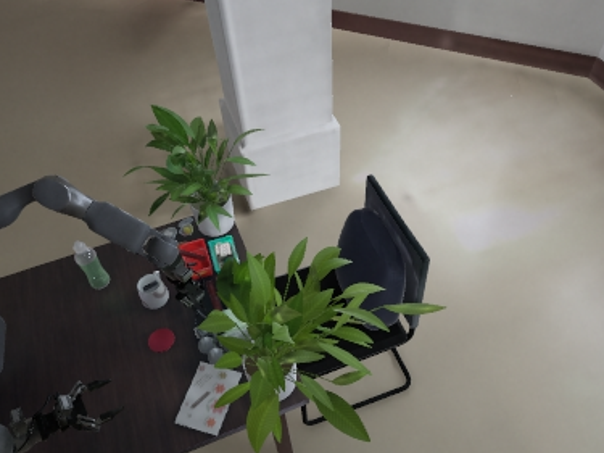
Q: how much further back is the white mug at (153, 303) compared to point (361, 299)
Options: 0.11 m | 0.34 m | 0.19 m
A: 0.34 m
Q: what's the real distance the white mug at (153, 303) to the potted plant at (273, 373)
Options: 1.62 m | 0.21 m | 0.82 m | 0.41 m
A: 0.82 m
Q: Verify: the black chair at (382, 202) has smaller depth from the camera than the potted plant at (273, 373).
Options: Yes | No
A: No
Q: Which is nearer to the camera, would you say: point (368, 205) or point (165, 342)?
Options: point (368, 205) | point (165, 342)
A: point (165, 342)
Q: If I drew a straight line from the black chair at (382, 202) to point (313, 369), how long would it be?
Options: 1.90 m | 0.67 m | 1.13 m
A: 0.67 m
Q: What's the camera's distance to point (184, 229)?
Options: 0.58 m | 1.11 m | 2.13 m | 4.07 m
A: 2.13 m
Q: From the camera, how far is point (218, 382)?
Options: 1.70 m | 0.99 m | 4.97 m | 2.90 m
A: 1.70 m
